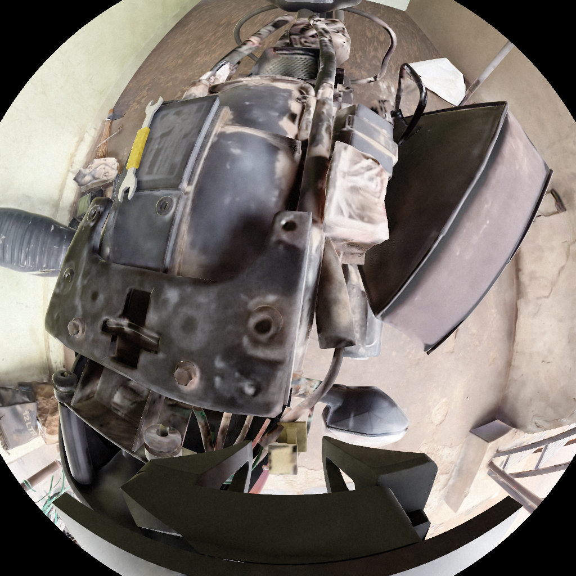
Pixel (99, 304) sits 113 millimeters from the camera.
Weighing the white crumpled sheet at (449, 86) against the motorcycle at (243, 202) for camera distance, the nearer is the motorcycle.
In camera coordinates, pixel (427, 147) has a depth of 252 millimeters.
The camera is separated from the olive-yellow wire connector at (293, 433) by 111 millimeters.
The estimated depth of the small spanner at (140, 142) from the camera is 146 millimeters.
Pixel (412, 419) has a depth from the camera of 903 millimeters.
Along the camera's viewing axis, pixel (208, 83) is 226 millimeters out.
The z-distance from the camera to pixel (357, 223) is 143 millimeters.
